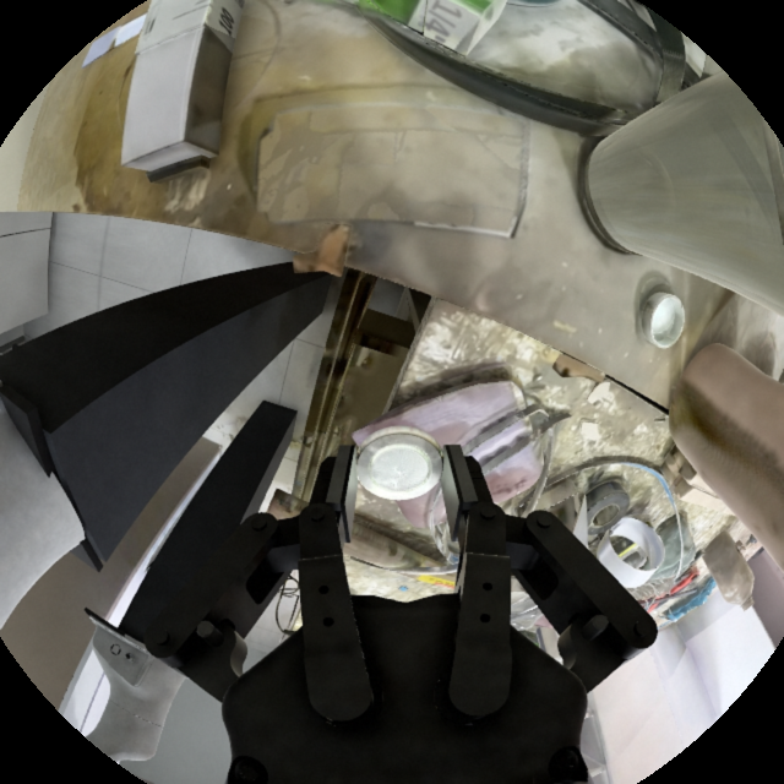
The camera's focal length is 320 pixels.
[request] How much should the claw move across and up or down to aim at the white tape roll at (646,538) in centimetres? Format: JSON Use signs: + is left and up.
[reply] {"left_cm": -32.0, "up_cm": -20.3}
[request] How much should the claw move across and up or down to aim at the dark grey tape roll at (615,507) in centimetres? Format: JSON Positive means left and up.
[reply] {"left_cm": -24.3, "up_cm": -14.7}
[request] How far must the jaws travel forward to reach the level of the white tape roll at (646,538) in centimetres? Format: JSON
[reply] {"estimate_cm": 7.0}
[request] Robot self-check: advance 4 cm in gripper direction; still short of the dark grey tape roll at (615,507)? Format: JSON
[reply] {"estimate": true}
